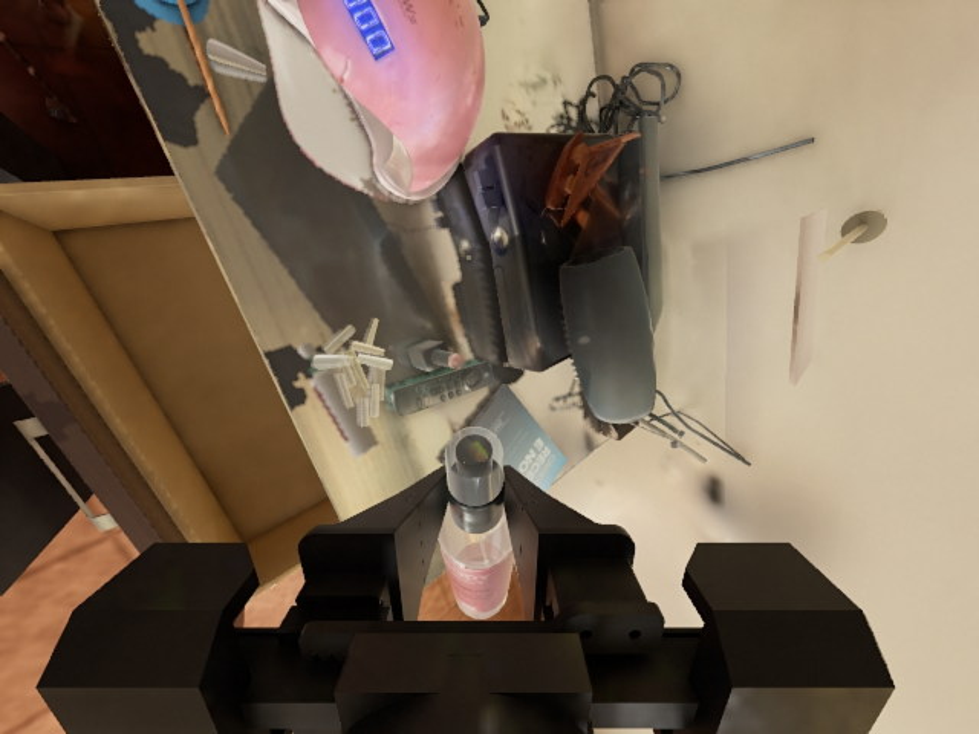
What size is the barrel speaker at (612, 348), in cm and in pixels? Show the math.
Physical span ≈ 21.9 cm
Edges: (590, 253), (630, 421)
Span in the image = sqrt((630 - 590)^2 + (421 - 253)^2) = 173 px
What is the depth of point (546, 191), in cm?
39.0
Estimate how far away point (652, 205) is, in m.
0.40
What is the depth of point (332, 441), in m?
0.36
